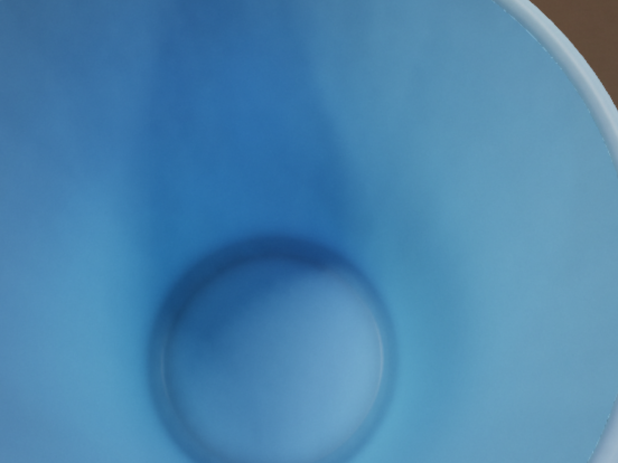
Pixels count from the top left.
- Work out which of the spot at pixel column 434, row 295 and the spot at pixel column 253, row 3 is closer to the camera. Format: JSON
- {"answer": "spot at pixel column 253, row 3"}
- Work out which of the spot at pixel column 400, row 424 and the spot at pixel column 138, row 72 is closer to the camera. Format: JSON
- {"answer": "spot at pixel column 138, row 72"}
- Work out which of the spot at pixel column 543, row 130 and the spot at pixel column 139, row 277 is closer to the camera. Format: JSON
- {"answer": "spot at pixel column 543, row 130"}
- Give me the range from the camera to the spot at pixel column 438, row 85. Answer in cm. Round it. Format: JSON
- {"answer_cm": 8}
